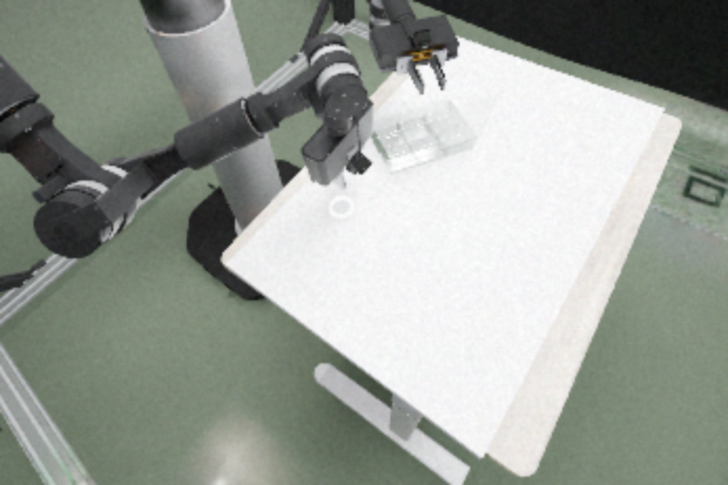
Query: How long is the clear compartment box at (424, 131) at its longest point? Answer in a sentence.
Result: Along its longest axis, the clear compartment box at (424, 131) measures 0.231 meters.
